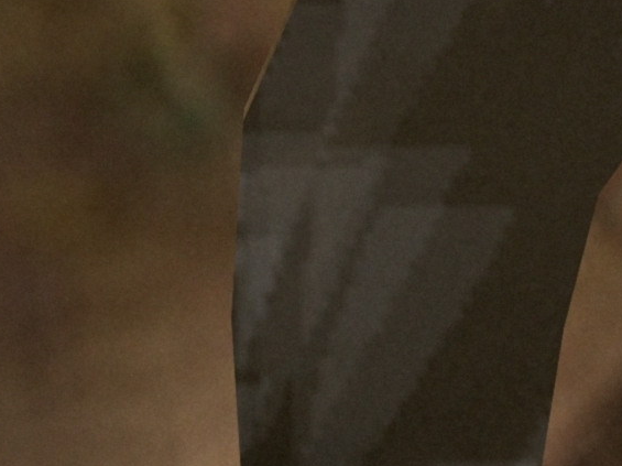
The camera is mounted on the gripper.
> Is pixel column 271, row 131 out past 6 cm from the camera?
Yes.
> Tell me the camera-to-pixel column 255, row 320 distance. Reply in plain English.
Maybe 8.1 cm.
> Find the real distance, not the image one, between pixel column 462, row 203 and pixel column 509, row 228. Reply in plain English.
Best guess: 0.3 cm.
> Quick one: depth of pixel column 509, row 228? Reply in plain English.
Its depth is about 7.7 cm.
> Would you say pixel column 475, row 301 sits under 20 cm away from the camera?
Yes.
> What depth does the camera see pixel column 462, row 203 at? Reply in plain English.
Pixel column 462, row 203 sits about 7.6 cm away.
